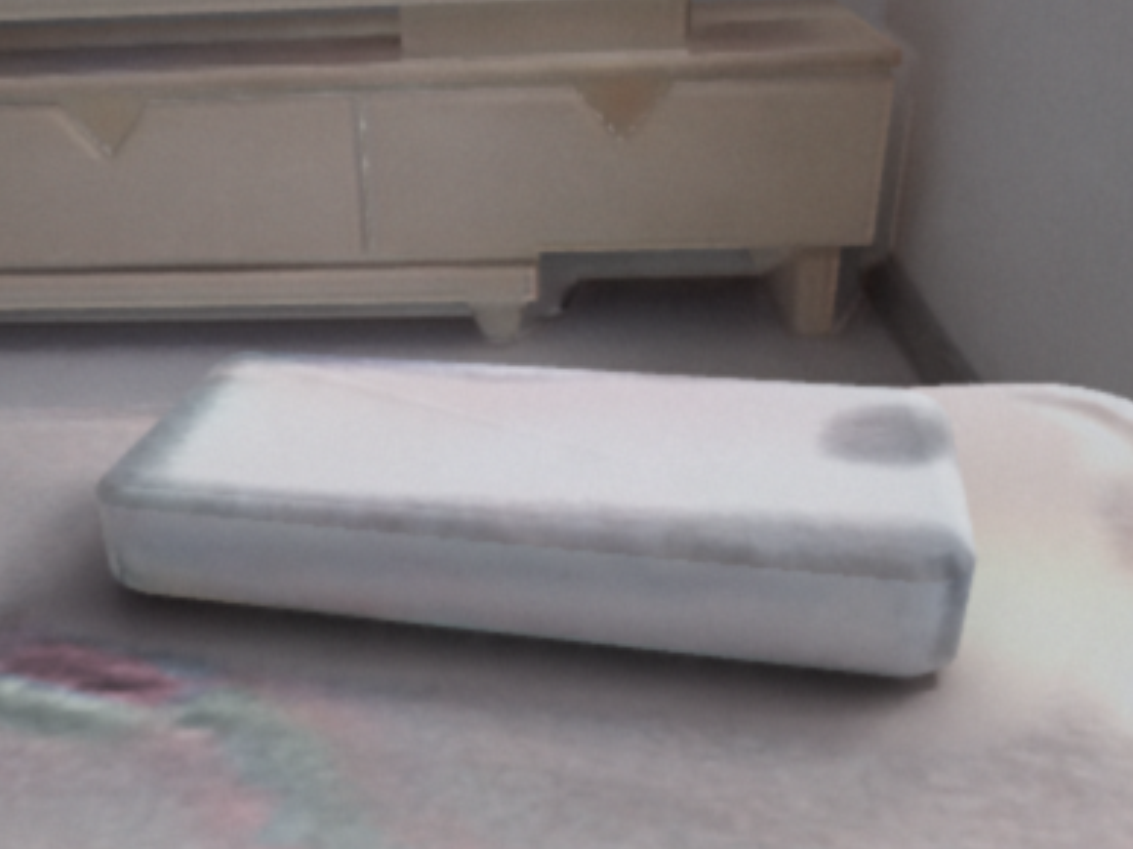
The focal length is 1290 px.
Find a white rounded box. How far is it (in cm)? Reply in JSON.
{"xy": [742, 487], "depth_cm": 21.1}
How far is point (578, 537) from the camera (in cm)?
20.2
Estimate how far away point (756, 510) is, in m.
0.20
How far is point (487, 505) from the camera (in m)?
0.21
